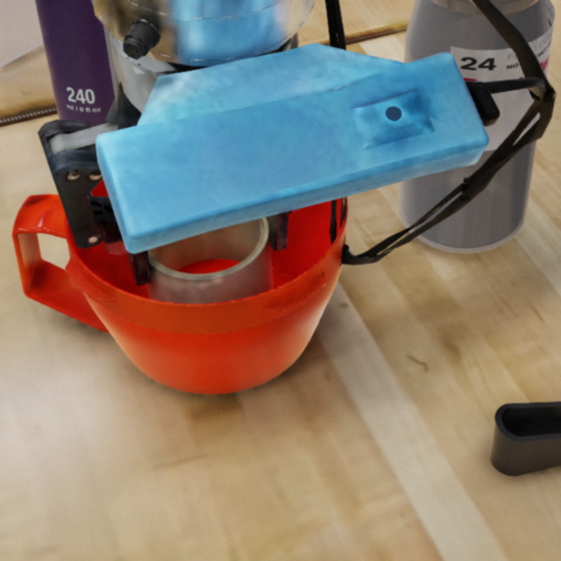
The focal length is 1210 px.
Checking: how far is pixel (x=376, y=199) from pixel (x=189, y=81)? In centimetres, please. 29.4
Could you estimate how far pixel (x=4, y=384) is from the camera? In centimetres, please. 60.8
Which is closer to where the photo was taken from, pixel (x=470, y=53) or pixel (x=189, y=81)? pixel (x=189, y=81)
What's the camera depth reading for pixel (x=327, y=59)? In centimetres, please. 43.4
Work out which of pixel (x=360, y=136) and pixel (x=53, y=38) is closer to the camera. pixel (x=360, y=136)
